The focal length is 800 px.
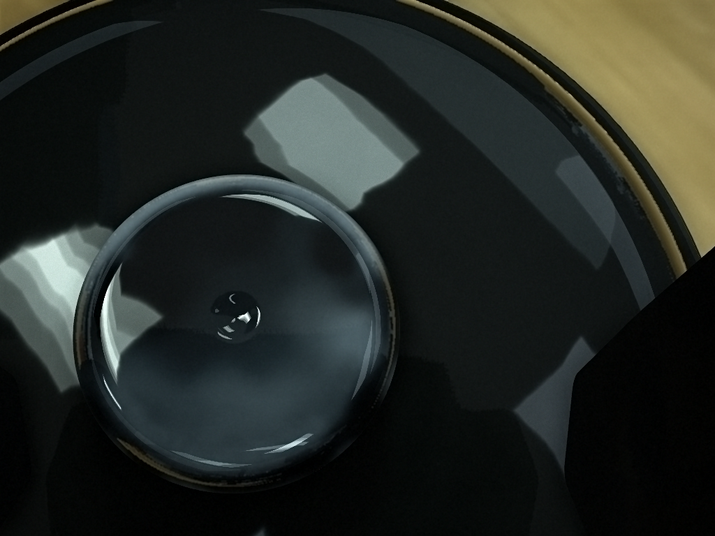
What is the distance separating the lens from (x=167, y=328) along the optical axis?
0.244 ft

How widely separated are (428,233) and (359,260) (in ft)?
0.069

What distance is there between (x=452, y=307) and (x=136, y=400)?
1.51 inches

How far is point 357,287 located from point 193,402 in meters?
0.018

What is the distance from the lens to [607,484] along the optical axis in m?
0.066

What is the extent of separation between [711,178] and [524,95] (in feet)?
0.118

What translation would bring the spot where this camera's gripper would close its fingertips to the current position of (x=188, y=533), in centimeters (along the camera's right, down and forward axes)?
(-1.2, 1.3, 0.6)

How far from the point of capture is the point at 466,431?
0.089 meters

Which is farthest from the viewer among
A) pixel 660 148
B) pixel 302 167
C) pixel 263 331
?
pixel 660 148

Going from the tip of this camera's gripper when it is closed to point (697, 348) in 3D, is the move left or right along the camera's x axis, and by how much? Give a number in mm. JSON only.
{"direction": "right", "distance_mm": 27}

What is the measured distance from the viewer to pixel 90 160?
0.098 m

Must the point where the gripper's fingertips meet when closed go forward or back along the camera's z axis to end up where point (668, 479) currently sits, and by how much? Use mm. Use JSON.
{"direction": "back", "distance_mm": 24}

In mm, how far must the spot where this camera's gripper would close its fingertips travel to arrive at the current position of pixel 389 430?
14

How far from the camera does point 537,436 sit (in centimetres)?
9.0

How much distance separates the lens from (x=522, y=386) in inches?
3.60

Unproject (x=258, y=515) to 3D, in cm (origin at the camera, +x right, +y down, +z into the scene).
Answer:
(-1.1, 2.6, 8.5)

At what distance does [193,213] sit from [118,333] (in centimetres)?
1.3

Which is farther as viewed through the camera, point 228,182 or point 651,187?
point 651,187

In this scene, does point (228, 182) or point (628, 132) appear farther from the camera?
point (628, 132)

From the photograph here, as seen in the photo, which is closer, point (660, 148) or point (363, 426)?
point (363, 426)

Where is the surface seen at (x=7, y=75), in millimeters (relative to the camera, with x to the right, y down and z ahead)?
(-45, -25, 103)

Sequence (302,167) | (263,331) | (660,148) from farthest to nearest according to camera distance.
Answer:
(660,148)
(302,167)
(263,331)

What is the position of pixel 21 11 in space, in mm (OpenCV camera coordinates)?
(-52, -40, 124)

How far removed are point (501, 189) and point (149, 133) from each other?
0.144ft

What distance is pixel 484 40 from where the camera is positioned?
0.357 ft

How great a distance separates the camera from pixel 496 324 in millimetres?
93

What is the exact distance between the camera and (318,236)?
0.078 m
